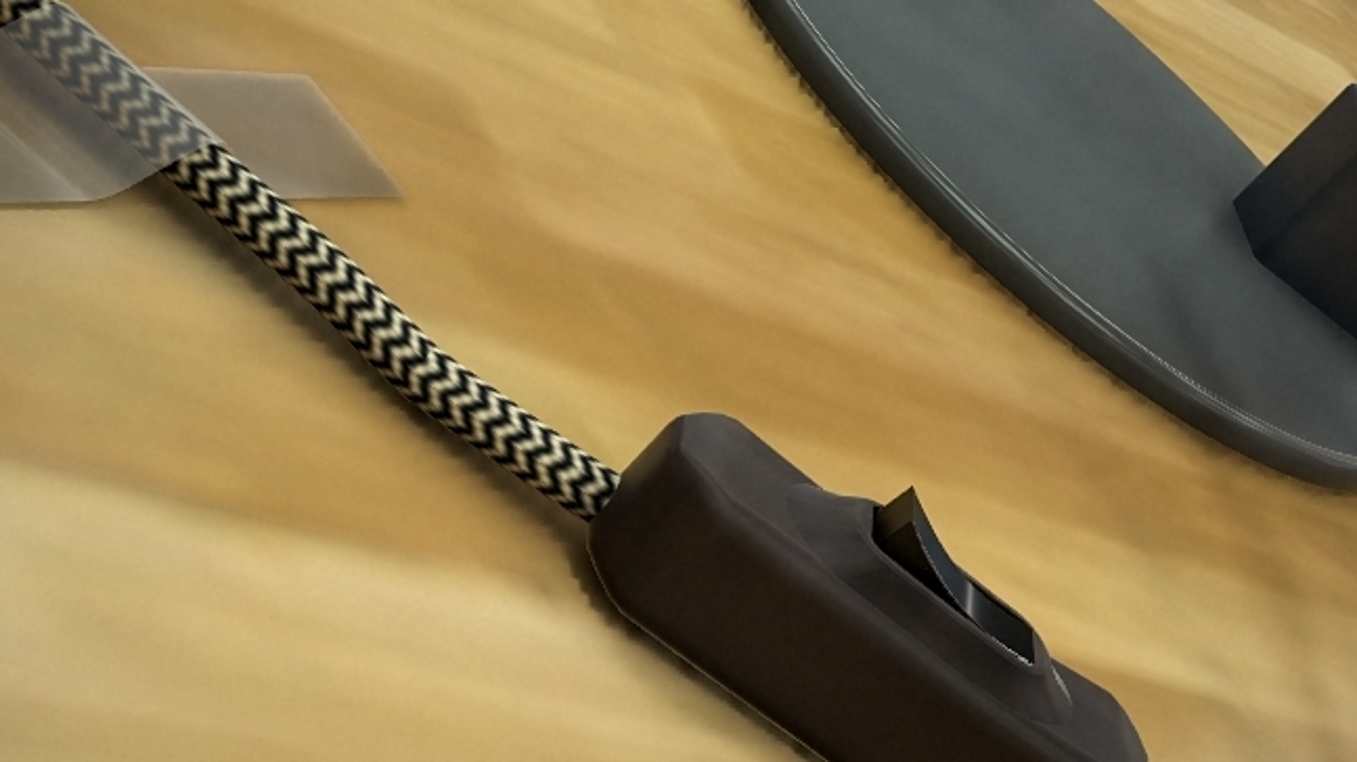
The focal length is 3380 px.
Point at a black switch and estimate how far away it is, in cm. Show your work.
Pixel: (878, 601)
Edge pixels: (806, 745), (946, 552)
Size in pixels = √((946 - 806)² + (745 - 552)²) = 238 px
True size ≈ 2.4 cm
Distance from the camera = focal length × true size / size in pixels = 3380 × 2.4 / 238 = 34.1 cm
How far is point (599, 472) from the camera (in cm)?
33.1
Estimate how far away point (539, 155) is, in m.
0.40
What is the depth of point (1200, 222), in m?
0.54
